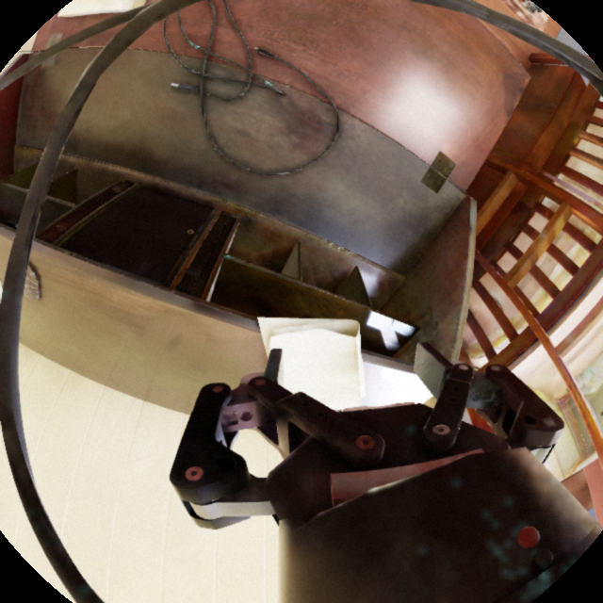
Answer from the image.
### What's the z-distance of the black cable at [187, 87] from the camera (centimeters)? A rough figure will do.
about 27 cm

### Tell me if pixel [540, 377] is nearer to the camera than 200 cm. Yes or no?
yes

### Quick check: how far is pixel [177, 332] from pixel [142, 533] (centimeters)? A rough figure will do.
about 34 cm

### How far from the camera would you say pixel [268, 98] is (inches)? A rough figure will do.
about 12 in

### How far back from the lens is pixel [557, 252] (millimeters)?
about 534 mm

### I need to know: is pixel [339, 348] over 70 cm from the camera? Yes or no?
no

